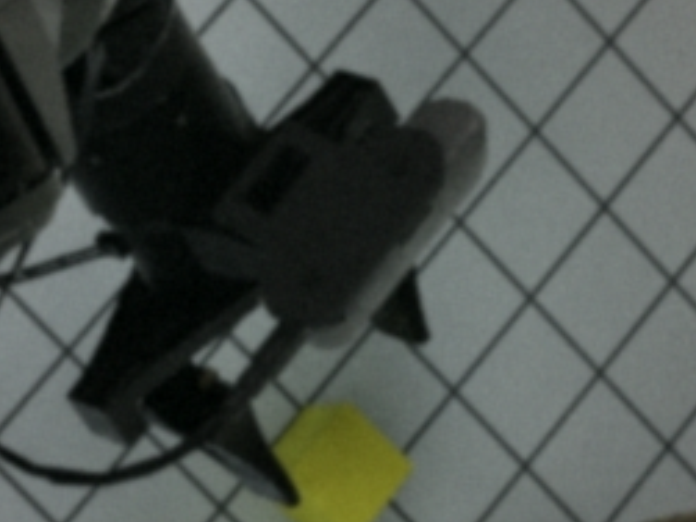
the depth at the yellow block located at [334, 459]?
about 1.38 meters
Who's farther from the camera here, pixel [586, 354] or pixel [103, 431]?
pixel [586, 354]
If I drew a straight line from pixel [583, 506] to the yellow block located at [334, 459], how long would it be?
about 0.12 meters
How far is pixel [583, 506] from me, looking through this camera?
about 1.46 meters
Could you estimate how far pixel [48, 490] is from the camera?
about 1.37 meters
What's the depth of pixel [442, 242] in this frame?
about 1.44 meters
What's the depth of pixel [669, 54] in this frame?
about 1.49 meters
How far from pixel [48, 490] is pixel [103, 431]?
about 0.11 meters
